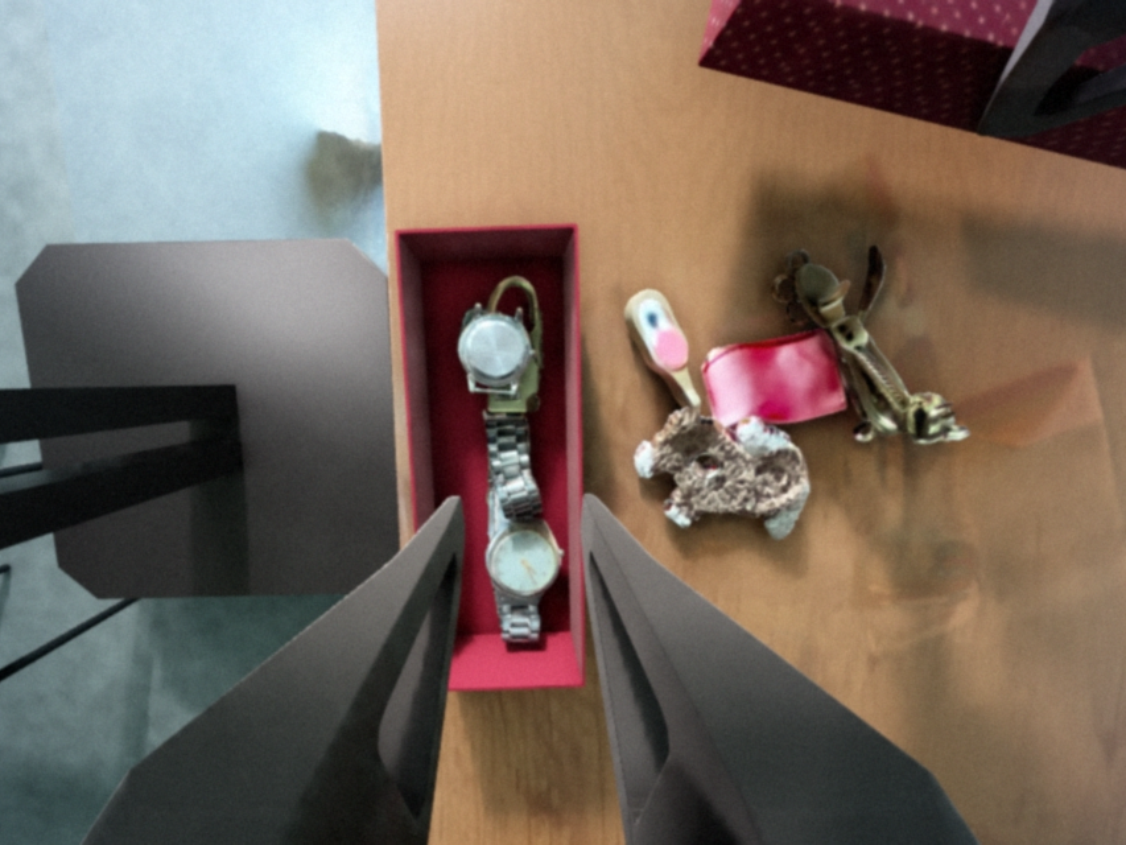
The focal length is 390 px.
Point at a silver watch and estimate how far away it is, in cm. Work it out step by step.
Pixel: (526, 557)
Endpoints: (522, 413), (526, 641)
Size in pixels = sqrt((526 - 522)**2 + (641 - 413)**2) = 228 px
True size ~ 9.9 cm
Distance = focal length * true size / size in pixels = 390 * 9.9 / 228 = 16.9 cm
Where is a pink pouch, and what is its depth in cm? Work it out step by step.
Pixel: (766, 379)
Endpoints: (765, 340), (780, 423)
Size in pixels = sqrt((780 - 765)**2 + (423 - 340)**2) = 84 px
True size ~ 3.6 cm
Distance = focal length * true size / size in pixels = 390 * 3.6 / 84 = 16.7 cm
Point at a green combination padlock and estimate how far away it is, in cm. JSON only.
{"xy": [524, 379], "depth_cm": 16.3}
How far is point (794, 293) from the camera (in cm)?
16.8
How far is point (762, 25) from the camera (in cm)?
11.6
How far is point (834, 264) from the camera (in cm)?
17.2
